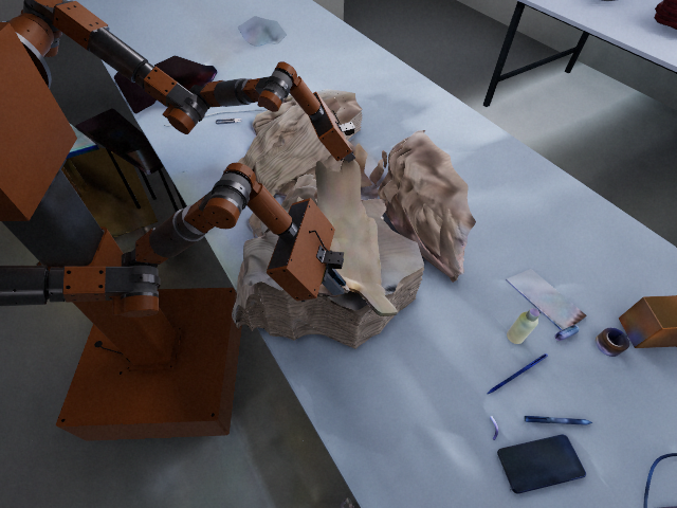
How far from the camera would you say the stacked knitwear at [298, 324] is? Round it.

98 centimeters

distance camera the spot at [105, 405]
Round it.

143 centimeters

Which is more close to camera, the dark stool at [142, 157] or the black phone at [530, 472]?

the black phone

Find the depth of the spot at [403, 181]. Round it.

113 centimeters

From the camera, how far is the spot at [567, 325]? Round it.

106 centimeters

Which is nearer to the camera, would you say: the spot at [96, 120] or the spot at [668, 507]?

the spot at [668, 507]

